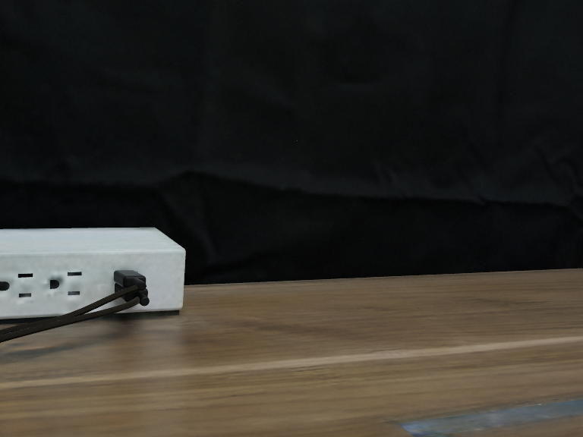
Query: distance pixel (69, 168) and pixel (154, 281)
I need it in centimeters. Number only.
Result: 16.4
Query: distance pixel (573, 20) and pixel (540, 234)
I need it in centimeters. Number only.
Result: 20.5
Query: distance pixel (395, 75) and pixel (452, 431)
I need it in centimeters. Number only.
Result: 41.9
Query: What is the distance between the camera and pixel (565, 48)? I need it in centimeters. Number only.
Result: 86.7
Query: pixel (154, 281) or pixel (540, 234) nearer to camera
Result: pixel (154, 281)
Query: Given pixel (452, 431) and pixel (395, 75), return the one farther from the camera.
Result: pixel (395, 75)
